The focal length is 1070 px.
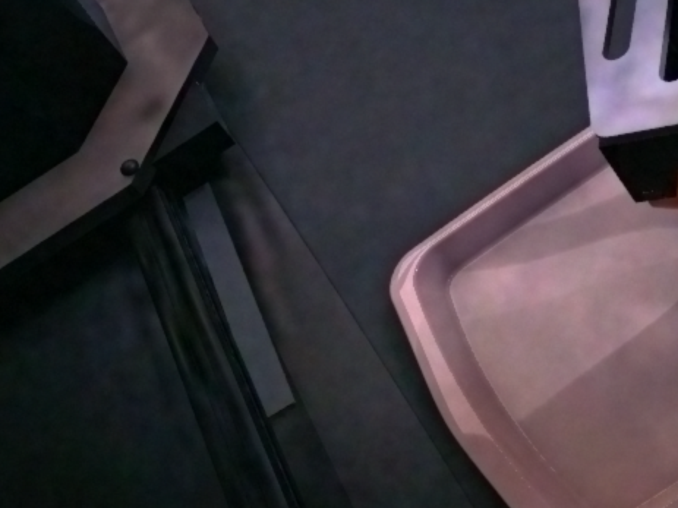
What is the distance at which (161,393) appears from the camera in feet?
1.460

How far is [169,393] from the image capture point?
17.46 inches

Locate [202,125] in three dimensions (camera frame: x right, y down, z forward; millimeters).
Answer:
(-58, -56, 478)

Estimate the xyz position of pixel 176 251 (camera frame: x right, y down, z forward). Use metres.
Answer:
(-0.066, -0.001, 0.457)

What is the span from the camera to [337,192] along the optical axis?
1.518 feet

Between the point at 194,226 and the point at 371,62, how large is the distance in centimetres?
11.0

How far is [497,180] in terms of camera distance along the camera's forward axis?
1.404 feet

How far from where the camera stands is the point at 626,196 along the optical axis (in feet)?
1.290

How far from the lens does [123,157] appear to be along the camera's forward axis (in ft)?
1.576

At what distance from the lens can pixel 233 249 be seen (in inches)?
18.50

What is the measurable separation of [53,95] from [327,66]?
12.1 cm

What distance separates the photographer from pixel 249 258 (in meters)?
0.465

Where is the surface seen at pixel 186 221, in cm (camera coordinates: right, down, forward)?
(-6.7, -1.4, 49.5)

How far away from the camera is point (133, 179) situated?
18.49 inches
